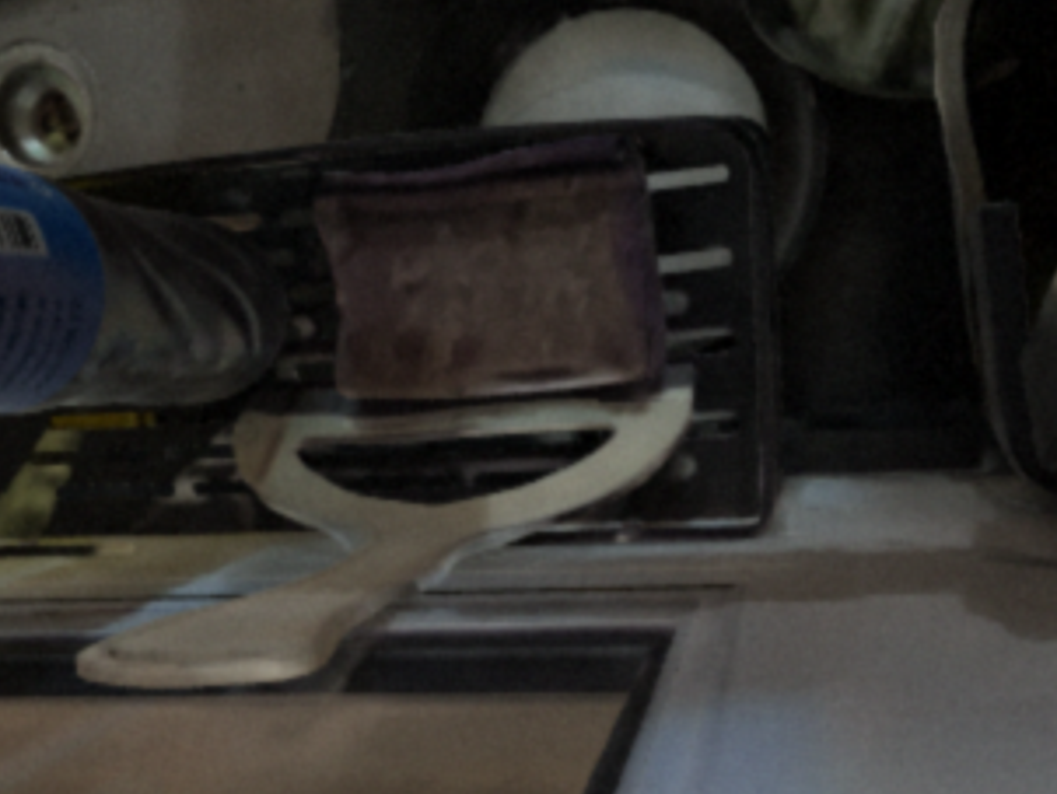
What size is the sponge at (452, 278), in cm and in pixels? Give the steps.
True size ≈ 11.0 cm
Opposite edges: (336, 293), (657, 253)
Size in pixels = √((657 − 336)² + (293 − 253)²) = 323 px
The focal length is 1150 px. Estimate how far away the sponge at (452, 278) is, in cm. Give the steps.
Depth = focal length × true size ÷ size in pixels = 1150 × 11.0 ÷ 323 = 39.2 cm
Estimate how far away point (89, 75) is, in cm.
79.7
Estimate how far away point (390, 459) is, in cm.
41.9
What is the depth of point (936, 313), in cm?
56.4
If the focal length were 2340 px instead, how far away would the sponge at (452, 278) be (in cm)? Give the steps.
Depth = focal length × true size ÷ size in pixels = 2340 × 11.0 ÷ 323 = 79.7 cm
